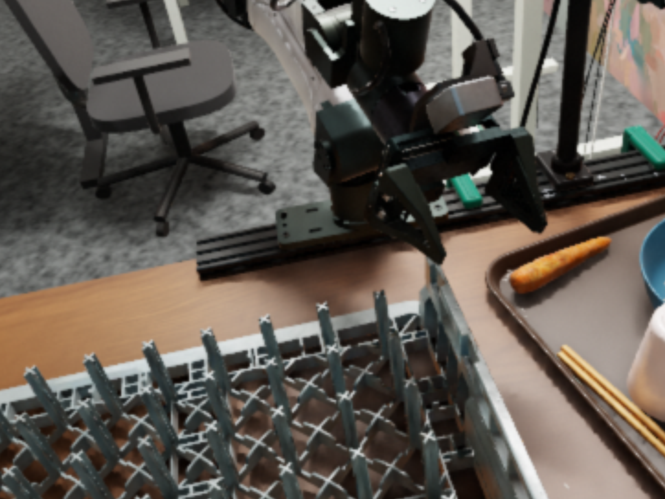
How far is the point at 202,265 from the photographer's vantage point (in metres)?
0.814

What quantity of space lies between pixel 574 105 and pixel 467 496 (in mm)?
449

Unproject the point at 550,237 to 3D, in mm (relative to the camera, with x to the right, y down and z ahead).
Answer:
(238, -12, 770)

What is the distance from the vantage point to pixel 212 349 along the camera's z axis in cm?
63.0

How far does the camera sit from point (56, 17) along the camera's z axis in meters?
2.020

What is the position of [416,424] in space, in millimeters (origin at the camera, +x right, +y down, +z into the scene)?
(69, 146, 575)

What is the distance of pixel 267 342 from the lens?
634 millimetres

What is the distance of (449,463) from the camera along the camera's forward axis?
22.61 inches

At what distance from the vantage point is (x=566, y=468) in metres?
0.573

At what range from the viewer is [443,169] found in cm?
58.2

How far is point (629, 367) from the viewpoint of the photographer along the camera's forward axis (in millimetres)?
640

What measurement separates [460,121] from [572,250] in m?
0.294

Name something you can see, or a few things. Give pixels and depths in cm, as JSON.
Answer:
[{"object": "orange carrot", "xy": [528, 274], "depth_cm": 71.2}]

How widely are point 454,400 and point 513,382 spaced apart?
68 mm
